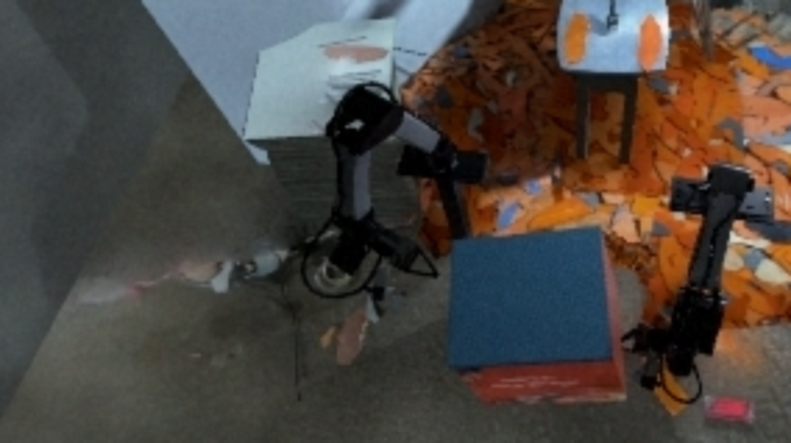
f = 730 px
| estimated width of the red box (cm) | 37 |
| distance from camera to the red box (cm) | 156 |
